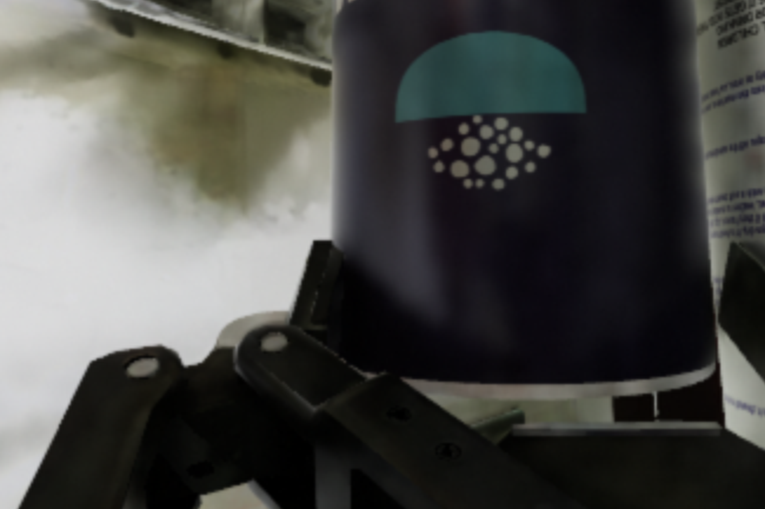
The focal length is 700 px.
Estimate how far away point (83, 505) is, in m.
0.078
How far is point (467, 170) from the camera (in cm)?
12.4
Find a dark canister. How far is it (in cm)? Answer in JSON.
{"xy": [521, 269], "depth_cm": 12.0}
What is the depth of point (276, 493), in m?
0.109
